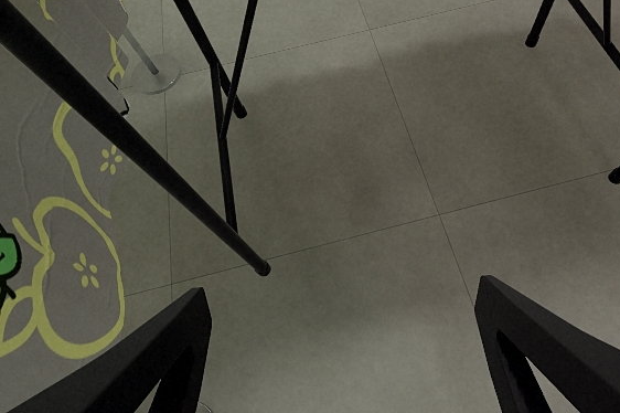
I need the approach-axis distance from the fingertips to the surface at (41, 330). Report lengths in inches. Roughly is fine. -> 8 inches
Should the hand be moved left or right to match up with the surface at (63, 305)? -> Left
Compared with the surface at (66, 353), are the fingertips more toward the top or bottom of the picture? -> Top
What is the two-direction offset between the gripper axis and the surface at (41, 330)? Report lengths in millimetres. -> 285 millimetres to the left; 222 millimetres down
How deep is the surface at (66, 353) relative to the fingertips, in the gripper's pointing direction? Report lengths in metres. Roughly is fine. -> 0.20 metres
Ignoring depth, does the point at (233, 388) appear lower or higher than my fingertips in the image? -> Lower
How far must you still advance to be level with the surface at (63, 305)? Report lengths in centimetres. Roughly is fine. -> 23 centimetres
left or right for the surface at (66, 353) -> Left
